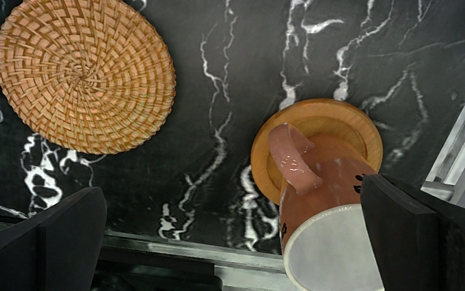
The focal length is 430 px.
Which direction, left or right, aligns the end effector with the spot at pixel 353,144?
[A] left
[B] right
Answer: [B] right
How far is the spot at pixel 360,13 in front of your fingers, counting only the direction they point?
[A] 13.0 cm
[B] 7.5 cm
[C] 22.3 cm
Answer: [A] 13.0 cm
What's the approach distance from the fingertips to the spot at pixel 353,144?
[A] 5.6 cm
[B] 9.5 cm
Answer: [B] 9.5 cm
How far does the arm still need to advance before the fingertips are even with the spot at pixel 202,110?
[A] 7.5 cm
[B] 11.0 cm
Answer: [B] 11.0 cm
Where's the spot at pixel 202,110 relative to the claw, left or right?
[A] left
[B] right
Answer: [A] left
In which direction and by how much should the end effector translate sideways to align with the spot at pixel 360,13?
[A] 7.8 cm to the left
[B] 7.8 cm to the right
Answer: [B] 7.8 cm to the right
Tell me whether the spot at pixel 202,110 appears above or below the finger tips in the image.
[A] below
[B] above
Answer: [B] above
